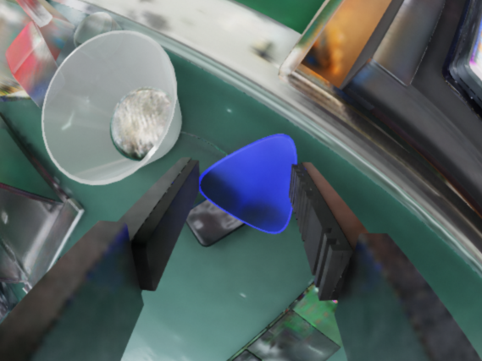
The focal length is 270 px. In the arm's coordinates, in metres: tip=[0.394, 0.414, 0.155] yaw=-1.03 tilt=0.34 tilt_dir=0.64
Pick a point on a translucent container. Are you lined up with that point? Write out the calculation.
Translucent container: pixel (86, 110)
Spot straight below the gripper: (249, 177)
Offset right in the image ~ -0.098 m
Offset up in the image ~ 0.038 m
Image right, in the arm's axes = (cos(yaw), sin(yaw)) = (cos(-1.03), sin(-1.03)) = (0.515, -0.857)
Image up, in the arm's axes = (-sin(yaw), cos(yaw)) = (0.857, 0.515)
Move = offset right * image right + offset up * image up = -0.098 * (0.515, -0.857) + 0.038 * (0.857, 0.515) = (-0.018, 0.104) m
New position = tip + move = (0.394, 0.414) + (-0.018, 0.104) = (0.376, 0.518) m
Length of the move = sqrt((-0.018)**2 + 0.104**2) = 0.106 m
Lined up (within 0.02 m)? 0.106 >= 0.02, so no
